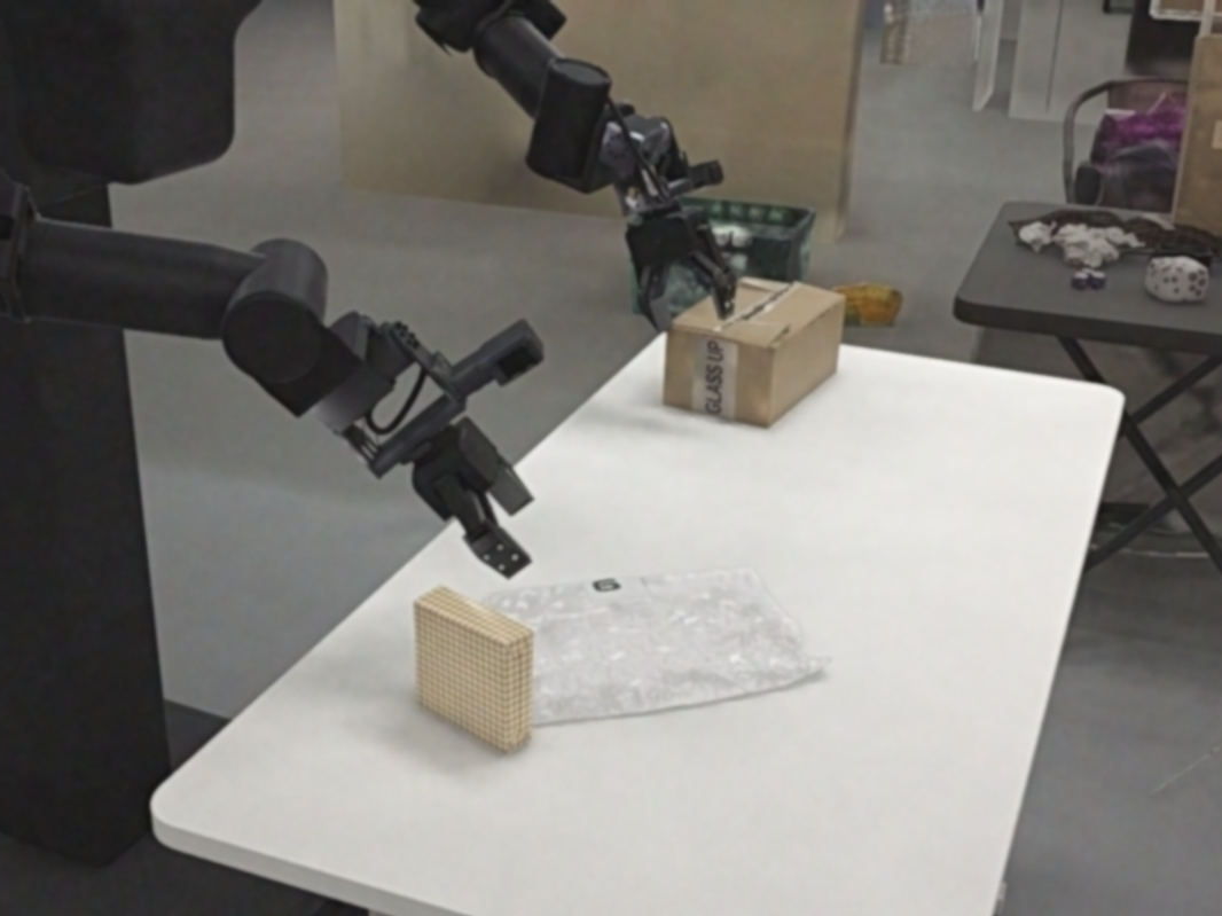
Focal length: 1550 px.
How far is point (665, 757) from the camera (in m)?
1.205
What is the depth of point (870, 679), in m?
1.315
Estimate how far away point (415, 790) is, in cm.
115.8
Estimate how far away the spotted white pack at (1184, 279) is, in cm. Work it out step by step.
Real size ≈ 9.4 cm
Edge pixels: (1146, 279), (1207, 279)
Size in the image = 1207 − 1146 = 61 px
Depth = focal length × real size ÷ size in the image = 1550 × 9.4 ÷ 61 = 238.9 cm
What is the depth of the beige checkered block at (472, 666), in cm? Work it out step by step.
Real size ≈ 10.8 cm
Edge pixels: (471, 735), (474, 600)
Size in the image = √((474 − 471)² + (735 − 600)²) = 135 px
Depth = focal length × real size ÷ size in the image = 1550 × 10.8 ÷ 135 = 124.0 cm
